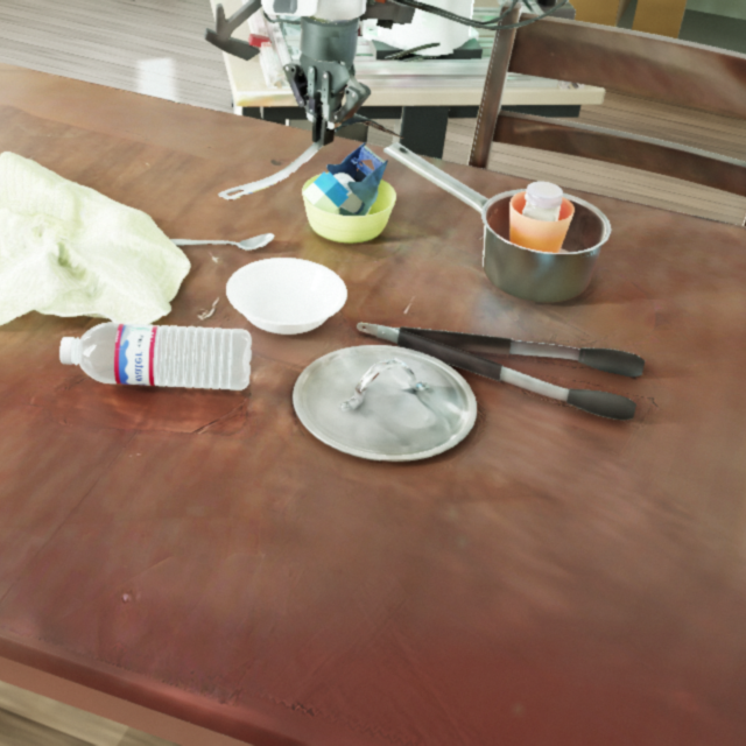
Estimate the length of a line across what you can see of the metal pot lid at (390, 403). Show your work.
True span ~ 19.2 cm
Opposite edges: (293, 403), (476, 403)
Span in pixels = 476 - 293 = 183 px
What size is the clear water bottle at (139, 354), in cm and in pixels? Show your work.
True span ~ 18.6 cm
Opposite edges: (71, 351), (250, 360)
Span in pixels = sqrt((250 - 71)**2 + (360 - 351)**2) = 179 px
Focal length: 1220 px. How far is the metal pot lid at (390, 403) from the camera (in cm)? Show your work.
Distance = focal length * true span / span in pixels = 1220 * 19.2 / 183 = 128.0 cm
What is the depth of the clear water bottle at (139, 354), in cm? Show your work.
Distance = focal length * true span / span in pixels = 1220 * 18.6 / 179 = 126.8 cm
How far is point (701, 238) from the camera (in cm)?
160.6
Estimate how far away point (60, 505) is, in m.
1.138
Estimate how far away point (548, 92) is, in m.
1.936
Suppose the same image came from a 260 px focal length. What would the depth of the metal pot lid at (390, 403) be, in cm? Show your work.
Distance = focal length * true span / span in pixels = 260 * 19.2 / 183 = 27.3 cm
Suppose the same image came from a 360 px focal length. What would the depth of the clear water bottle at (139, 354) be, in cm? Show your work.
Distance = focal length * true span / span in pixels = 360 * 18.6 / 179 = 37.4 cm
